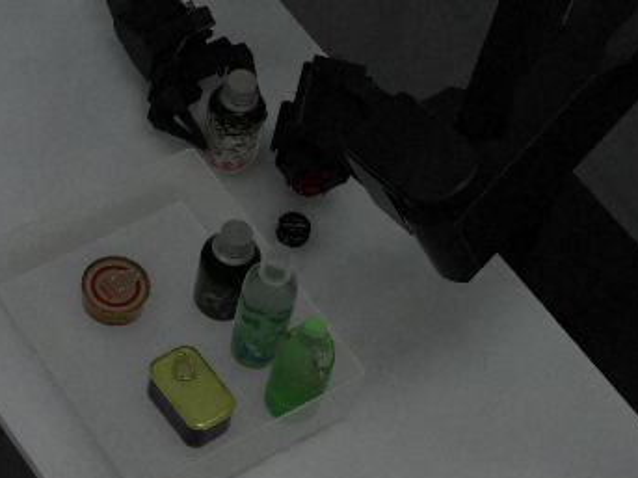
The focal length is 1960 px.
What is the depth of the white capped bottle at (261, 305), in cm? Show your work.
Real size ≈ 5.6 cm
Edge pixels: (240, 299), (291, 314)
Apparent size = √((291 − 240)² + (314 − 299)²) = 53 px
Depth = focal length × real size ÷ apparent size = 1960 × 5.6 ÷ 53 = 207.1 cm
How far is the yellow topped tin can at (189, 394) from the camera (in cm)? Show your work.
Real size ≈ 10.5 cm
Edge pixels: (160, 356), (221, 434)
Apparent size = √((221 − 160)² + (434 − 356)²) = 99 px
Depth = focal length × real size ÷ apparent size = 1960 × 10.5 ÷ 99 = 207.9 cm
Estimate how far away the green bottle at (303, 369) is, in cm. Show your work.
Real size ≈ 6.0 cm
Edge pixels: (273, 359), (328, 378)
Apparent size = √((328 − 273)² + (378 − 359)²) = 58 px
Depth = focal length × real size ÷ apparent size = 1960 × 6.0 ÷ 58 = 202.8 cm
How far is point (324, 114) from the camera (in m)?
2.006
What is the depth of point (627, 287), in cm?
287.4
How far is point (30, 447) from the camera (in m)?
2.060
